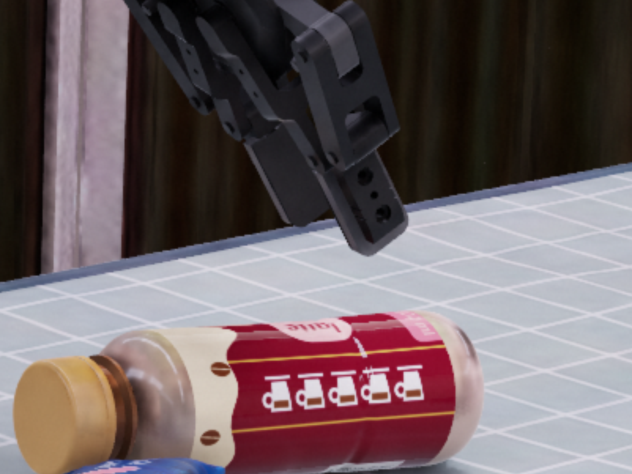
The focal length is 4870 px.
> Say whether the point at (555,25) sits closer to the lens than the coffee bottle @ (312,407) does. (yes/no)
no
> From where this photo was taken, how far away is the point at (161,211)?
8.4 feet
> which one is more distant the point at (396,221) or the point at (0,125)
the point at (0,125)
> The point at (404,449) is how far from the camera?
5.6 feet
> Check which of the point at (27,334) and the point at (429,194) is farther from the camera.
the point at (429,194)
